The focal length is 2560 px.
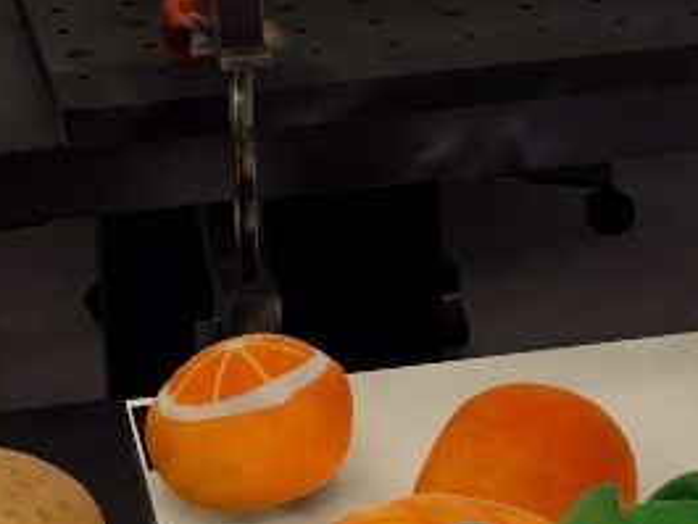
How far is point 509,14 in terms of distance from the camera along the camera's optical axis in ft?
2.808

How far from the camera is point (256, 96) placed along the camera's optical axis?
794mm

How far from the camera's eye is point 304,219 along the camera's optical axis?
3.712 feet

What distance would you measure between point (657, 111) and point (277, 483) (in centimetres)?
20.9

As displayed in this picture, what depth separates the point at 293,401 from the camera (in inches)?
27.08

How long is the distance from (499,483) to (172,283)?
1.251 m

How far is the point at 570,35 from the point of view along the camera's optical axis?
32.77 inches

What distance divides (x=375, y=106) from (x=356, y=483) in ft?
0.450

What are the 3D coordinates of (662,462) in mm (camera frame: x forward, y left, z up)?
(729, -87, -56)

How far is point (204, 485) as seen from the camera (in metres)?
0.696

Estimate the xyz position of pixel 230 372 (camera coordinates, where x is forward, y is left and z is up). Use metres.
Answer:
(0.699, 0.032, -0.030)

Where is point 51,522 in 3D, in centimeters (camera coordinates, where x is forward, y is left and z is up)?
(57.5, 6.7, -5.8)

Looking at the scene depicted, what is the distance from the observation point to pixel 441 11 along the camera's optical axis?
861 mm

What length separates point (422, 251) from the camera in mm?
1150

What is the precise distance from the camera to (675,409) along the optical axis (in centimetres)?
76.0
